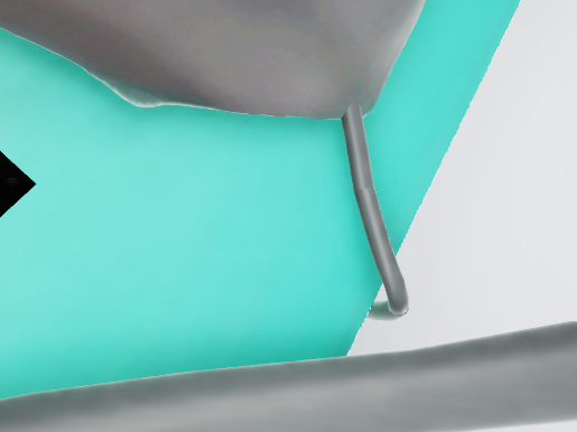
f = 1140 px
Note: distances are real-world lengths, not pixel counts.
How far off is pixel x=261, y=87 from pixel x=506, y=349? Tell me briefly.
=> I get 7.2 centimetres.
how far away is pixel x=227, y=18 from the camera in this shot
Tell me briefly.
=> Around 20.6 centimetres.
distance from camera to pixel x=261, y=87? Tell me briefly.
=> Depth: 21.5 centimetres.
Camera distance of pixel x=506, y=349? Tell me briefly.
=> It's roughly 23.2 centimetres from the lens.
